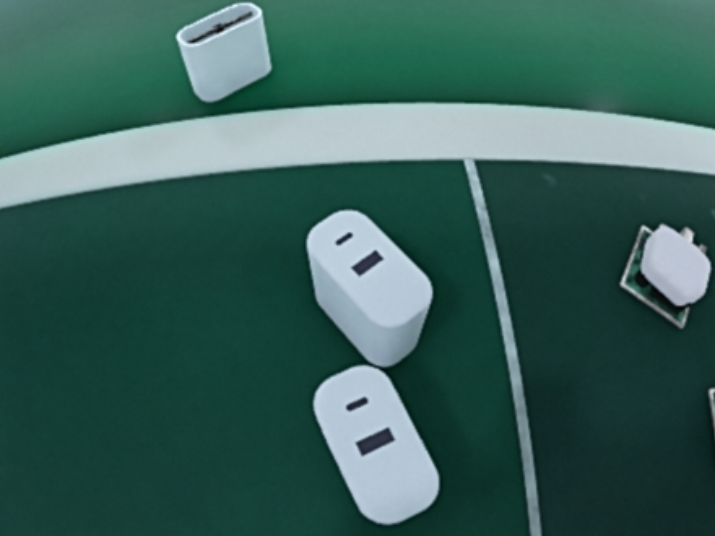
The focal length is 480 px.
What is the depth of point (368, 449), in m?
0.133
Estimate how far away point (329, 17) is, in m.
0.280
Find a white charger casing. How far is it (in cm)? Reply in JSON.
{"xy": [372, 283], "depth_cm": 15.3}
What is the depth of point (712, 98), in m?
0.257
